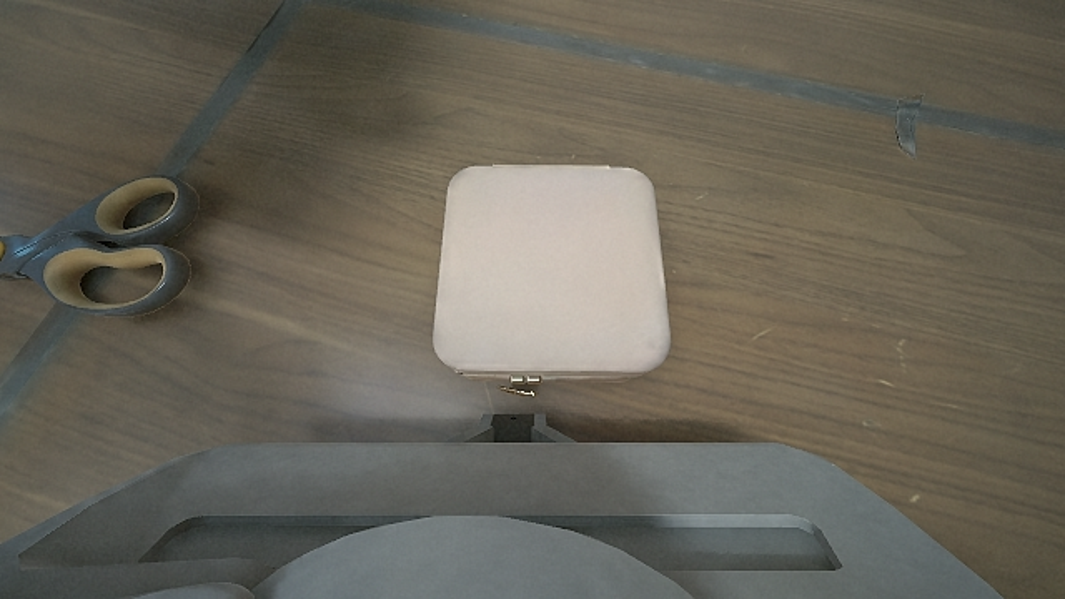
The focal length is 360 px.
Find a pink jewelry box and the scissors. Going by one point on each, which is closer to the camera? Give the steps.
Pink jewelry box: pixel (536, 292), depth ~ 15.5 cm
Scissors: pixel (27, 260), depth ~ 19.3 cm
Depths: 15.5 < 19.3
Closer to the camera: pink jewelry box
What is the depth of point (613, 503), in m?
0.089
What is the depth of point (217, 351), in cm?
19.4
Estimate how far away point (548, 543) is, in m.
0.043
